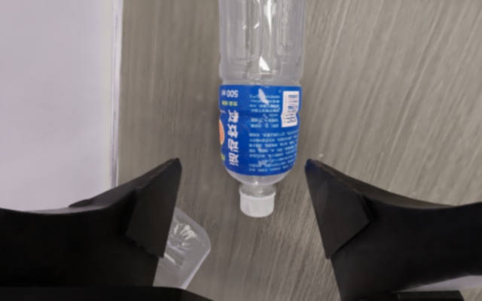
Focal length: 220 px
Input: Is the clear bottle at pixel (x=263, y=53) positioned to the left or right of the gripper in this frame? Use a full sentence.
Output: Compared with the jaws, the clear bottle at pixel (x=263, y=53) is off to the right.
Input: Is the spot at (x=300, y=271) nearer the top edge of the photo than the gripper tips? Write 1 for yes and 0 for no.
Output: 0.
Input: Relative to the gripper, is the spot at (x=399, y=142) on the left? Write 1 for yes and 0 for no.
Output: 0
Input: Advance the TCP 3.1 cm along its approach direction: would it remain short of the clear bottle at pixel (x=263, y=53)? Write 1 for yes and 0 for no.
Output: 1
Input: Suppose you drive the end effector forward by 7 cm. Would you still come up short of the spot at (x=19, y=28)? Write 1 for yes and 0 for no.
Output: 1
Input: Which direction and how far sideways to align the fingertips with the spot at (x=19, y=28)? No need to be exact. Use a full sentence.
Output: The lateral offset of the spot at (x=19, y=28) from the gripper fingertips is 18 cm left.
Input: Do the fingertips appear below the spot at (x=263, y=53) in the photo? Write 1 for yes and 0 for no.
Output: 1.
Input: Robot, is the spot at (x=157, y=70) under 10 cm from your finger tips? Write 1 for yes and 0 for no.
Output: 0
